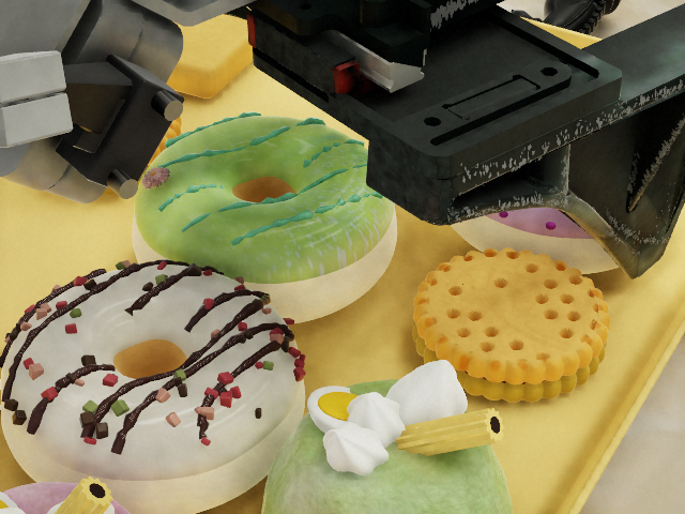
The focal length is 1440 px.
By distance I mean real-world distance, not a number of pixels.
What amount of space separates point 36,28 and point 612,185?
0.461ft

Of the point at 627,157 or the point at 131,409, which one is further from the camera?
the point at 627,157

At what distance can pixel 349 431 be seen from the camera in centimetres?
27.8

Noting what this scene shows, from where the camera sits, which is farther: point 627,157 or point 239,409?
point 627,157

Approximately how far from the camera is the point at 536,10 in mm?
507

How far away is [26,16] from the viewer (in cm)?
26.9

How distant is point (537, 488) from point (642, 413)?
0.132 ft

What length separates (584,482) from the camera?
0.305 metres

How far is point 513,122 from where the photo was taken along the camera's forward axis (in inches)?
10.68

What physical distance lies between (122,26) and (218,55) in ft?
0.598

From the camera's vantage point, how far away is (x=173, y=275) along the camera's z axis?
0.332 metres

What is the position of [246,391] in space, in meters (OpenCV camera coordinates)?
(-0.020, 0.029, 0.305)

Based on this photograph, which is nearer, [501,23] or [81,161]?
[81,161]

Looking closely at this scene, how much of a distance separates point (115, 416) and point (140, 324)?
3.4 centimetres

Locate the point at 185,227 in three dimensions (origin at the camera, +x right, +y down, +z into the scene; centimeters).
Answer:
(-3.8, -0.7, 35.1)

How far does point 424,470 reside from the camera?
27.9 cm

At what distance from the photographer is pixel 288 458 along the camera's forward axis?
29.0 centimetres

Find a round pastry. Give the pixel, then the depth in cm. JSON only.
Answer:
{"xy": [557, 330], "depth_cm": 34.5}
